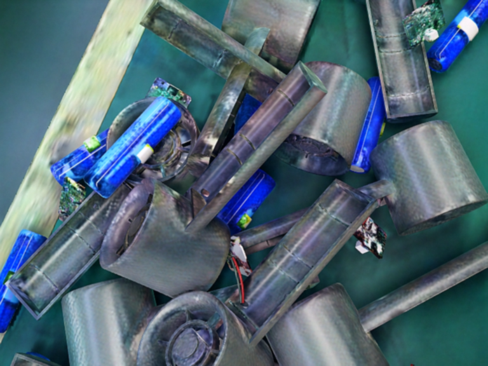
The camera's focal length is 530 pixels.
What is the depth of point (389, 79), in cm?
34.2
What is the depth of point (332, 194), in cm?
30.0
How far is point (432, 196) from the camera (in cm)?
28.6
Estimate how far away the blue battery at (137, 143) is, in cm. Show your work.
Actual size ≈ 6.3 cm
Edge pixels: (94, 190), (174, 104)
Size in the image = sqrt((174 - 94)^2 + (190 - 104)^2) = 117 px
Distance = focal length * actual size / size in the image = 530 * 6.3 / 117 = 28.5 cm
